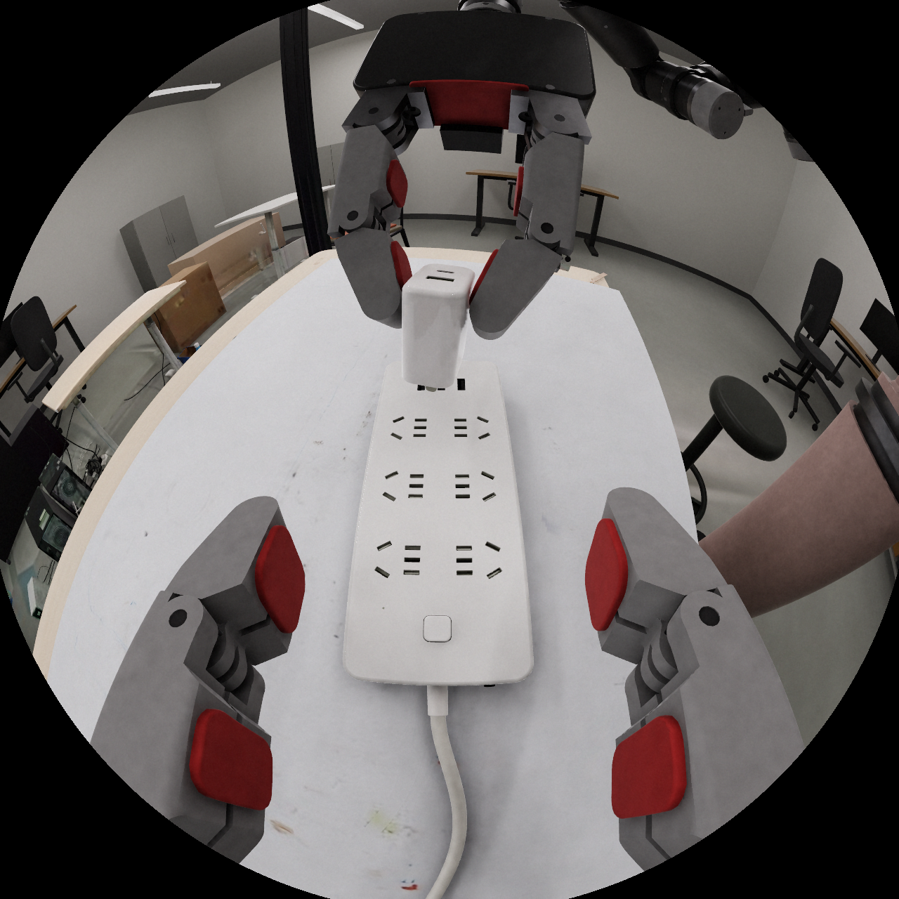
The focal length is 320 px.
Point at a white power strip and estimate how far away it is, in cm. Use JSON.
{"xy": [446, 504], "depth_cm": 16.6}
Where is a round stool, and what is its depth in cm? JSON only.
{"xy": [759, 432], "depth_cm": 48.8}
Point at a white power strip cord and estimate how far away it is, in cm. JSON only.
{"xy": [441, 741], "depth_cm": 10.3}
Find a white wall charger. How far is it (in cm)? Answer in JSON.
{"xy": [430, 325], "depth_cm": 13.0}
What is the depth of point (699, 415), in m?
1.301
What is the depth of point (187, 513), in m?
0.186
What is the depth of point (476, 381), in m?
0.224
